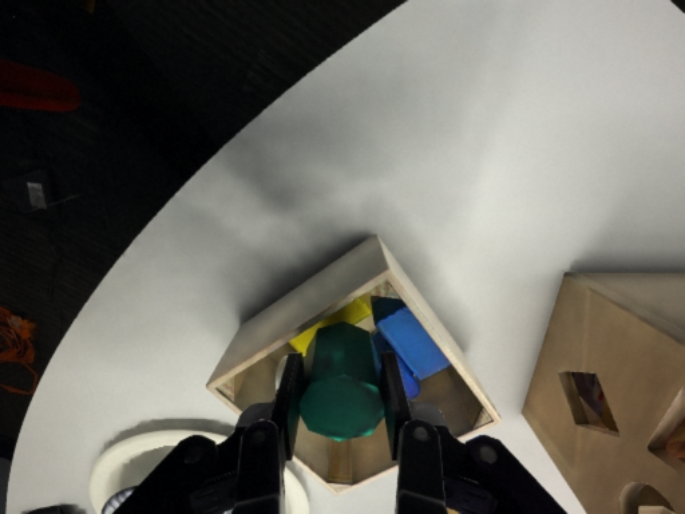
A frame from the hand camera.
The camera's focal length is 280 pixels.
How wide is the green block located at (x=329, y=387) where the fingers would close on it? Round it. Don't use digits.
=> four centimetres
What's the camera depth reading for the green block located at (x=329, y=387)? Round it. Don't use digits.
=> twelve centimetres
